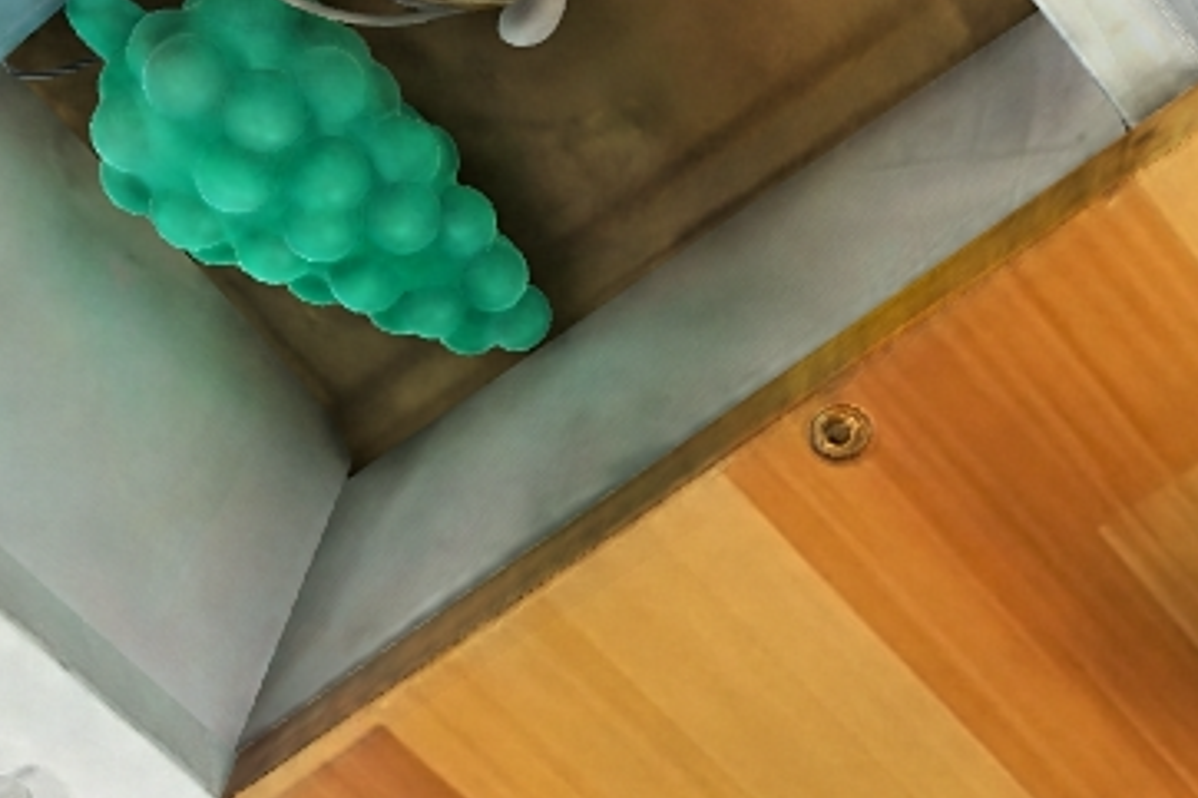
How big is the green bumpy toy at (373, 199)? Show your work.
Actual size: about 8.2 cm
Endpoints: (76, 31), (545, 297)
Apparent size = sqrt((545 - 76)^2 + (297 - 31)^2) = 539 px
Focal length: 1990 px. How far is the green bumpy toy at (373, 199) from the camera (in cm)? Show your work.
Depth = focal length * actual size / apparent size = 1990 * 8.2 / 539 = 30.3 cm
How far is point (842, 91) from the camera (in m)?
0.301
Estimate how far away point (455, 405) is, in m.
0.338
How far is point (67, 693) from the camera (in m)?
0.261
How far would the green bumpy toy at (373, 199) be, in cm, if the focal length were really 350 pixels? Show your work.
Depth = focal length * actual size / apparent size = 350 * 8.2 / 539 = 5.3 cm
